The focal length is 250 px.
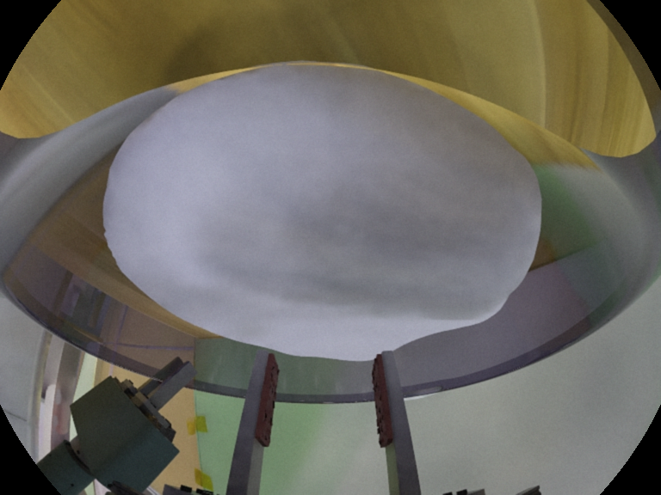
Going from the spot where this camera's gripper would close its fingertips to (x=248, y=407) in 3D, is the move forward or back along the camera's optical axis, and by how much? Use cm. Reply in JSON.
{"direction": "back", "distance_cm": 2.8}

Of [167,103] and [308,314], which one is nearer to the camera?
[167,103]

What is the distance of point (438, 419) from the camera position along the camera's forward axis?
1.000 feet

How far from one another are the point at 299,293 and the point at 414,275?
56mm

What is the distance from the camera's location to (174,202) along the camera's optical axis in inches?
3.09

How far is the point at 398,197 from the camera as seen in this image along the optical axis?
6.5 cm

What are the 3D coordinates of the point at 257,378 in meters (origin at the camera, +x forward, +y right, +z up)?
(0.091, -0.030, -0.054)

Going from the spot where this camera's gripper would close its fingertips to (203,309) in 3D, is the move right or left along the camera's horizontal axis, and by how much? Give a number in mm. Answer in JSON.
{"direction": "left", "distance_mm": 86}

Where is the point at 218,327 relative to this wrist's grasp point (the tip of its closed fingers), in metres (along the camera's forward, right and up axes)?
(0.066, -0.084, -0.008)

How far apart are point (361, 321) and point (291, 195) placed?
129mm

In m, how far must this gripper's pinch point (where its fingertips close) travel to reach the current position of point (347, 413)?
0.364

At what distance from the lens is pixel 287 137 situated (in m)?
0.065

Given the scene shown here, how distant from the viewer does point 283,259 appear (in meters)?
0.084

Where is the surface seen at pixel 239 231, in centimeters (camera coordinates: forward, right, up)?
(8.0, -3.0, 0.5)

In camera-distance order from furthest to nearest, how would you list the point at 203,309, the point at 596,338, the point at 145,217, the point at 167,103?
the point at 596,338, the point at 203,309, the point at 145,217, the point at 167,103

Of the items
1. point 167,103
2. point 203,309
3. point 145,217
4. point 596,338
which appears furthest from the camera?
point 596,338

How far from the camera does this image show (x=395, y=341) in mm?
206

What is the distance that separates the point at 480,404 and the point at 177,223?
1.402 ft

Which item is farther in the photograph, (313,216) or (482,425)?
(482,425)

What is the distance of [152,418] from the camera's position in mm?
136

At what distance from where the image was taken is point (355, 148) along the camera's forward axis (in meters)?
0.066

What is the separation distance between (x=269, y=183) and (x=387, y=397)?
3.46 inches

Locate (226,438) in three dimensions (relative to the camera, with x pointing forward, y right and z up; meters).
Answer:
(0.462, -0.257, -0.475)

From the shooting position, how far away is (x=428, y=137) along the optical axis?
0.065 m

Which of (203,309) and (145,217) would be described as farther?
(203,309)

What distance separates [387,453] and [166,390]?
22.9cm

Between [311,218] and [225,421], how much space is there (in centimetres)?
65.4
